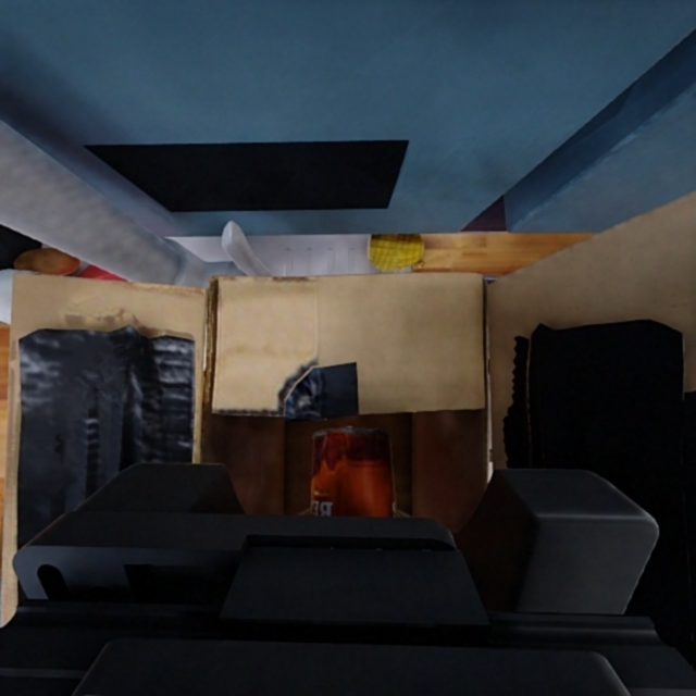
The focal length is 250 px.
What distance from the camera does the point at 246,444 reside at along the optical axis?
0.415 ft

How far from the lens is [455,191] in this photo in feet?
0.403

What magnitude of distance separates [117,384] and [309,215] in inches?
4.76

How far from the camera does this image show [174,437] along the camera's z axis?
0.087m

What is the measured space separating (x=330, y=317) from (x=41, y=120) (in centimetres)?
11.3

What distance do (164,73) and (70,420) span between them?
0.106m

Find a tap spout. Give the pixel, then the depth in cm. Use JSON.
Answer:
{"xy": [82, 223], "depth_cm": 9.0}

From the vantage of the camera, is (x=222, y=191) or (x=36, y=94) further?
(x=222, y=191)

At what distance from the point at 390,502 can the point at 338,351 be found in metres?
0.080

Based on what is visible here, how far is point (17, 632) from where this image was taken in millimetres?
29

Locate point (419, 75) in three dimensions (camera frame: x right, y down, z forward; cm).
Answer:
(2.0, -7.6, 6.9)

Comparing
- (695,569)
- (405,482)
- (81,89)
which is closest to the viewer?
(695,569)

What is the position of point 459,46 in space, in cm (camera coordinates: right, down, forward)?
(2.8, -7.6, 6.3)

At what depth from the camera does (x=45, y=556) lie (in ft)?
0.107

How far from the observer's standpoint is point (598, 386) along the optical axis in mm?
62

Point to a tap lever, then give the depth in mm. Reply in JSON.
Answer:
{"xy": [245, 255], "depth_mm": 118}

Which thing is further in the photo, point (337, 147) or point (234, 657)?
point (337, 147)

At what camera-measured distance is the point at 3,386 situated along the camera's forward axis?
207mm

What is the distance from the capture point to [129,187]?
0.116 m
